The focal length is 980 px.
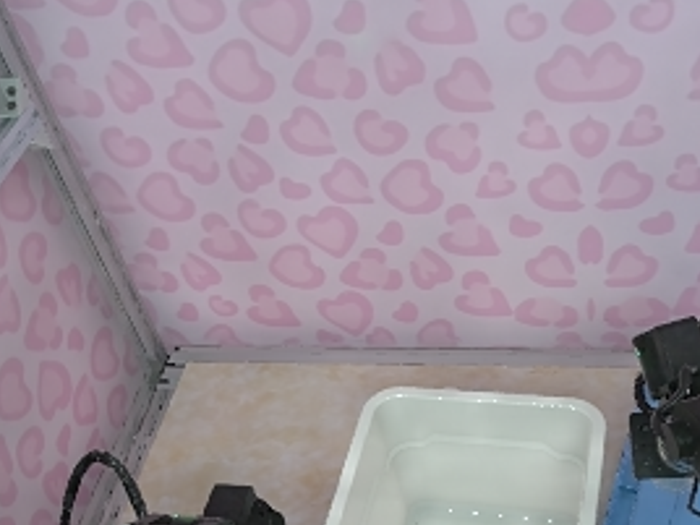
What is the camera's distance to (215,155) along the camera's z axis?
114.0 cm

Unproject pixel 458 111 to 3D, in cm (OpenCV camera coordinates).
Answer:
(11.3, -15.4, 104.3)

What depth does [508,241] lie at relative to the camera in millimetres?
1135

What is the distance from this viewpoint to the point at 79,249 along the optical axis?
4.053 feet

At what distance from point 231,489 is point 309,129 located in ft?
1.400

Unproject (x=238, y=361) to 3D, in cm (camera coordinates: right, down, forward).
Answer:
(-15.1, 13.7, 132.0)

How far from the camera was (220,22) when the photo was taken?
1.032m

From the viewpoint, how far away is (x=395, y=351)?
1.278 m

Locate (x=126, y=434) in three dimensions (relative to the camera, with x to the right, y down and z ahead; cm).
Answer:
(-29.8, 23.1, 128.7)

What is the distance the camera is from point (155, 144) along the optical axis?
114.6 centimetres

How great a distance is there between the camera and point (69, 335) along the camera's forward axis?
1.208 metres

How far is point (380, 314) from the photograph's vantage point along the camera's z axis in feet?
4.098

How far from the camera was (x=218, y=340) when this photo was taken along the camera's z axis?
134.4 cm
